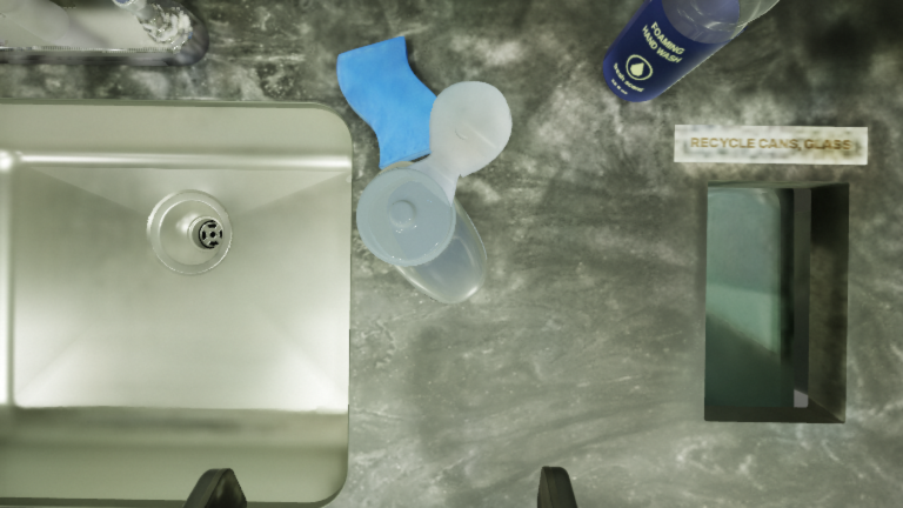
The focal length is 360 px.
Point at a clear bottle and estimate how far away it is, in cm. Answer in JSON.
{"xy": [395, 224], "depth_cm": 10.7}
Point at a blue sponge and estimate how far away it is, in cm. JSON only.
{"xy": [399, 97], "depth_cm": 32.9}
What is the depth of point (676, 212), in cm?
34.8
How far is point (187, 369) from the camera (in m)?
0.49
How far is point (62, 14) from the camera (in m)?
0.32
